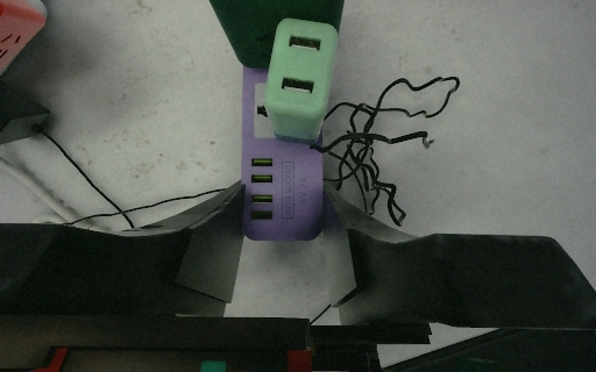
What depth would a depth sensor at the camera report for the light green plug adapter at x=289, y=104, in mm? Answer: About 88 mm
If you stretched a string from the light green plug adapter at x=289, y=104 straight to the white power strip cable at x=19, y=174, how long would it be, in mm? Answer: About 254 mm
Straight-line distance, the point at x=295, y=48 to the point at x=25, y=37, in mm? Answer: About 224 mm
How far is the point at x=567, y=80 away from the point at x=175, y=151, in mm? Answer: About 311 mm
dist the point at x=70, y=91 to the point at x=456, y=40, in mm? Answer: About 321 mm
